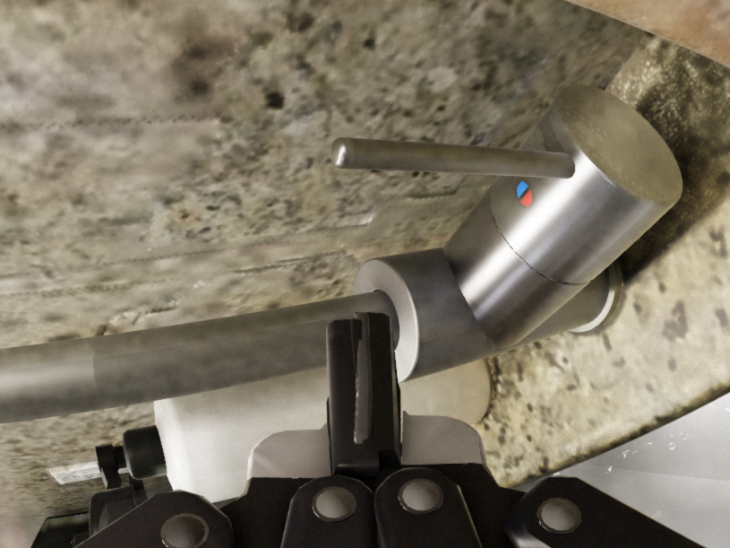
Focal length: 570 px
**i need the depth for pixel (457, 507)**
6.9 cm

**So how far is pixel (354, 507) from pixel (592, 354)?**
20.6 cm

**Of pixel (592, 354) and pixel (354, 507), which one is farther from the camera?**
Pixel (592, 354)

